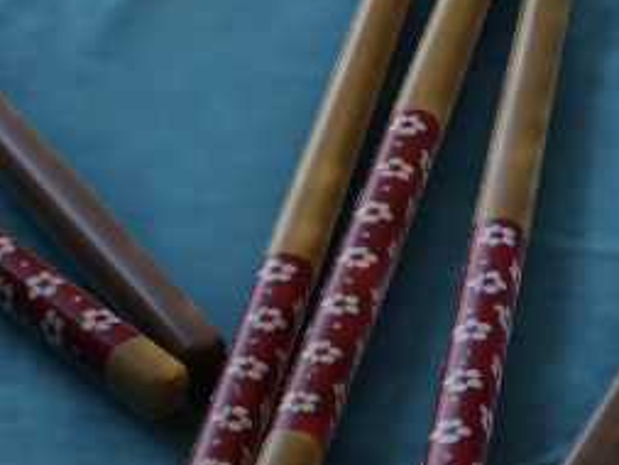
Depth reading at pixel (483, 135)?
0.634 metres

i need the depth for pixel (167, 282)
0.591 metres

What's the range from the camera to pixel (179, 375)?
0.576 metres

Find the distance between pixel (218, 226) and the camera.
0.615 metres

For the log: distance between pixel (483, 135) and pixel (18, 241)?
0.071 metres

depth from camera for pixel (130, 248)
0.597 metres

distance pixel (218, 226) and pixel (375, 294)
0.033 metres

